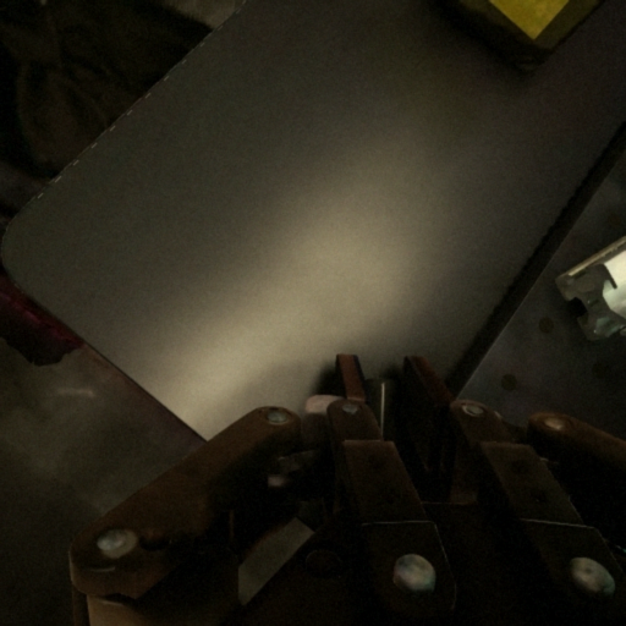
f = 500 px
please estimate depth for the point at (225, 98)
Looking through the camera, the point at (225, 98) is about 189 mm away.
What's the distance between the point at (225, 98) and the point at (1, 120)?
From the point at (225, 98) to the point at (1, 120) it is 935 mm.
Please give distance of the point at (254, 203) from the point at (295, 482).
A straight line from the point at (254, 203) to the point at (295, 482) would be 105 mm long.
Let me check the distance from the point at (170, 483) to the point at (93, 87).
From the point at (170, 483) to the point at (93, 87) it is 1035 mm.
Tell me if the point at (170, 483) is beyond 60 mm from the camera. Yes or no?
yes
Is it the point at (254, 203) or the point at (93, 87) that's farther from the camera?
Of the point at (254, 203) and the point at (93, 87), the camera is farther from the point at (93, 87).
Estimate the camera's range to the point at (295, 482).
Seen from the camera, the point at (295, 482) lies at a depth of 123 mm.
